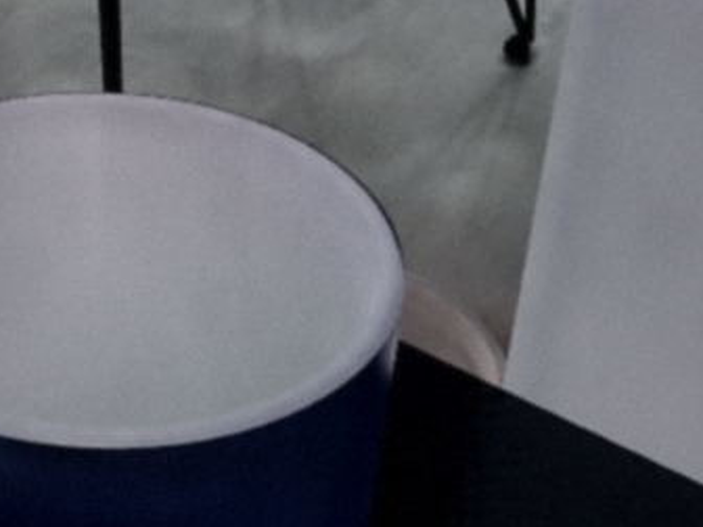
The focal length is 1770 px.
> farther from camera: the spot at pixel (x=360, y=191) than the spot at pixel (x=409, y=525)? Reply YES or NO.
NO
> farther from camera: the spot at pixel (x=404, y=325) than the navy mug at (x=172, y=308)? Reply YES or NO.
YES
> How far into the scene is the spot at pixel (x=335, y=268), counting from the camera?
25.6 cm
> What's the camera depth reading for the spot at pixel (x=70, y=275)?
27.6 cm
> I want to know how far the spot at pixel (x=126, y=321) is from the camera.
28.4 cm
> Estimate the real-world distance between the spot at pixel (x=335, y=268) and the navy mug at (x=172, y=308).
3.7 cm
